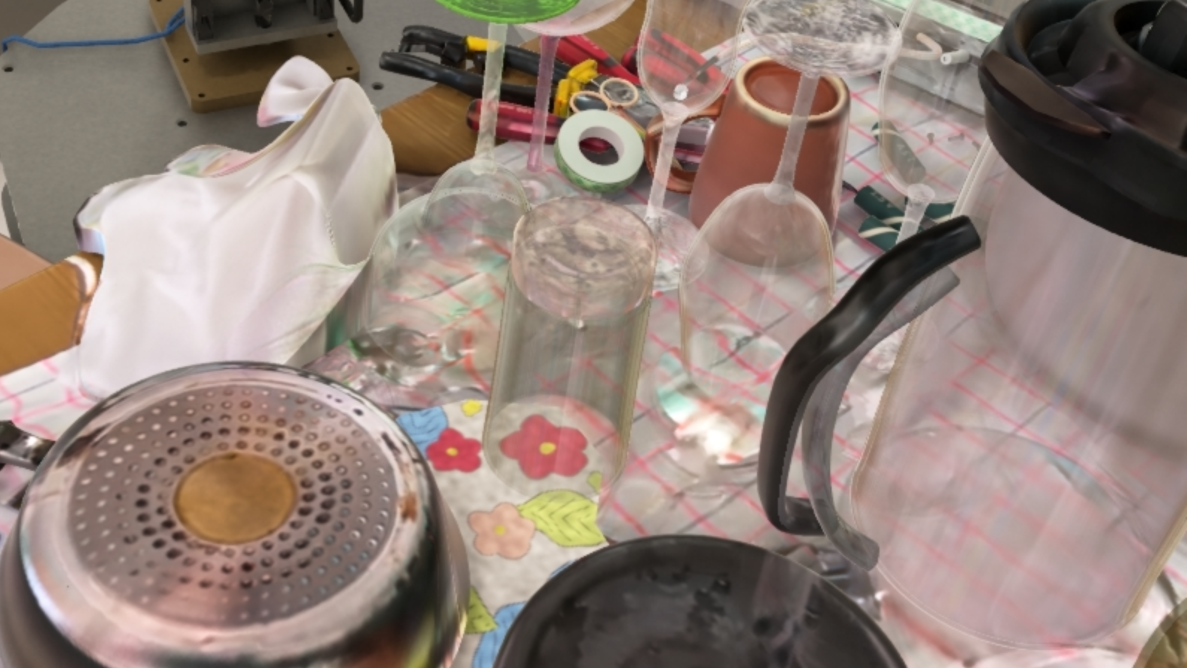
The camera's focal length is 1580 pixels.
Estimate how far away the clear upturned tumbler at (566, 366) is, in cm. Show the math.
True span ≈ 14.6 cm
Edges: (546, 502), (593, 197)
Apparent span = sqrt((593 - 546)^2 + (502 - 197)^2) = 309 px
Distance = focal length * true span / apparent span = 1580 * 14.6 / 309 = 74.7 cm
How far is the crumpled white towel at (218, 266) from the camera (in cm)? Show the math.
True span ≈ 19.3 cm
Edges: (79, 362), (392, 149)
Apparent span = sqrt((392 - 79)^2 + (362 - 149)^2) = 379 px
Distance = focal length * true span / apparent span = 1580 * 19.3 / 379 = 80.5 cm
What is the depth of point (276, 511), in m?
0.653
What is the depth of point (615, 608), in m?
0.652
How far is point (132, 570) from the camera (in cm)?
62.6
